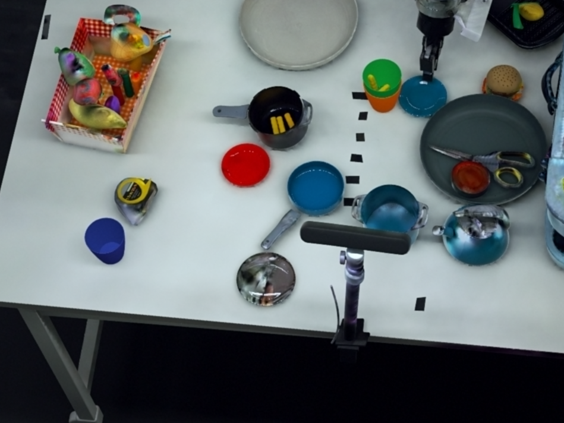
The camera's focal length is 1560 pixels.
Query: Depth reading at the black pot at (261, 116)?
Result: 3.18 m
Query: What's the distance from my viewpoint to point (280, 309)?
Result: 2.99 m
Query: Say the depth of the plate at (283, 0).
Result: 3.32 m
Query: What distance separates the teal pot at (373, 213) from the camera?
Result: 3.07 m
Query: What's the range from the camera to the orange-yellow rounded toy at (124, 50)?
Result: 3.15 m
